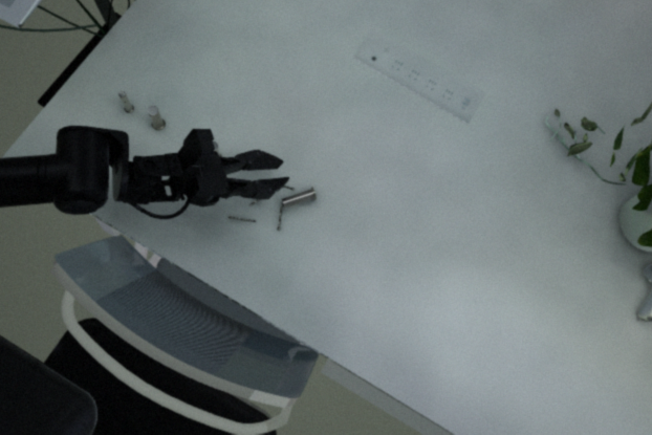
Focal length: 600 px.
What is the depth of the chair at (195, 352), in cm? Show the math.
Physical size ≈ 43.3 cm
Edge pixels: (53, 266), (290, 410)
Size in the image = √((290 − 53)² + (410 − 266)²) = 277 px
Depth = focal length × physical size / size in the image = 600 × 43.3 / 277 = 93.8 cm
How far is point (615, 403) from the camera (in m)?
1.140
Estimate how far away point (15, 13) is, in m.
1.049
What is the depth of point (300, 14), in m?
1.313
